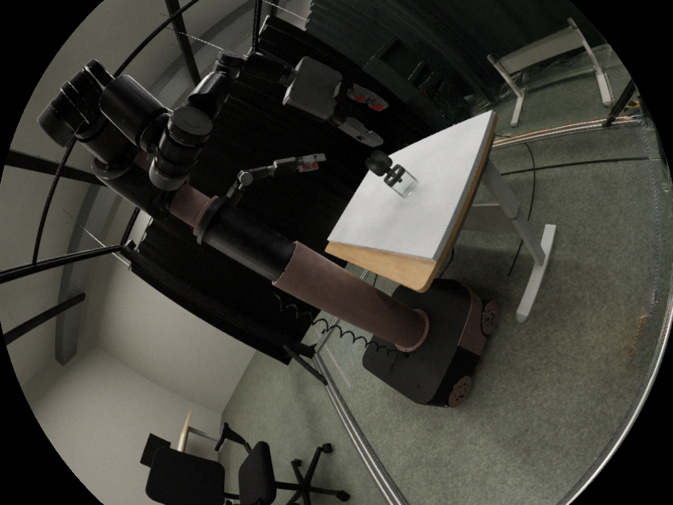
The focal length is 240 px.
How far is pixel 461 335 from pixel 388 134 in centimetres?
185.6

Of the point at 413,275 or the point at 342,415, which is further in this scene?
the point at 342,415

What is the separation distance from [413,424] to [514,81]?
265.1 centimetres

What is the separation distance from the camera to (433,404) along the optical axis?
2.213 ft

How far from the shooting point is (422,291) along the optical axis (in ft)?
1.601

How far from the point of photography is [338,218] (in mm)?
2408

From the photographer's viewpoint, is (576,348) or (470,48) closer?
(576,348)

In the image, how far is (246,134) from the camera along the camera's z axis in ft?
6.699

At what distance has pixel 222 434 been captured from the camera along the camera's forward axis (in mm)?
1023

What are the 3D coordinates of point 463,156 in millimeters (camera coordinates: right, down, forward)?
(342, -260, 540)

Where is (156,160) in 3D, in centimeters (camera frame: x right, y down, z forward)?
(-29.7, -15.1, 28.9)

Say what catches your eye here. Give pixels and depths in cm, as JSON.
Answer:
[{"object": "chair", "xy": [198, 478], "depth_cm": 76.8}, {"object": "clear jar", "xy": [395, 177], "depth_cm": 65.5}]

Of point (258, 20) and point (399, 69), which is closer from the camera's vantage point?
point (258, 20)

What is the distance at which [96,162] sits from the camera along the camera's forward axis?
33.8 centimetres

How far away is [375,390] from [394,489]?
603 mm

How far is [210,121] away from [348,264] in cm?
222.1

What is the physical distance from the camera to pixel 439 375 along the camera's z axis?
26.85 inches

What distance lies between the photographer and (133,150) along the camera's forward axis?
0.390 metres
